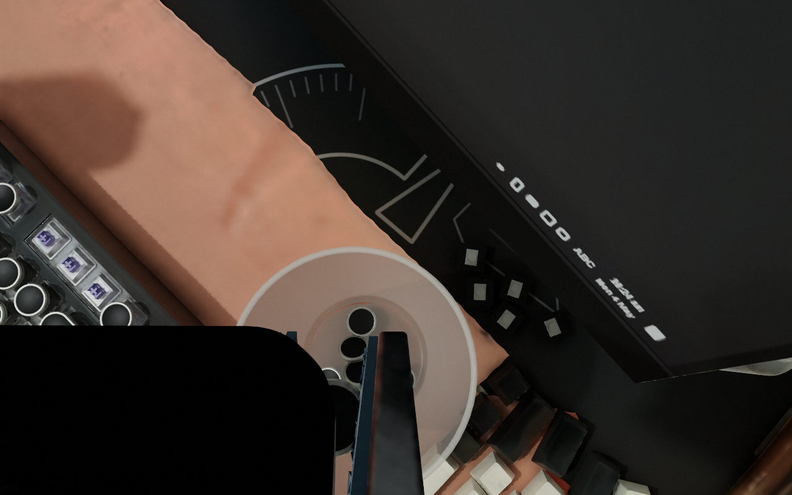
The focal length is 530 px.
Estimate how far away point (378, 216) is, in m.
0.309
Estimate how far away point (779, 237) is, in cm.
11.1
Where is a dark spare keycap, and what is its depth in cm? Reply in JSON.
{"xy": [513, 382], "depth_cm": 28.4}
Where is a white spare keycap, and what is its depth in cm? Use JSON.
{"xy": [490, 477], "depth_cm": 27.6}
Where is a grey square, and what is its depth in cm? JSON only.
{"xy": [485, 290], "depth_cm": 29.4}
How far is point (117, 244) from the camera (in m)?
0.295
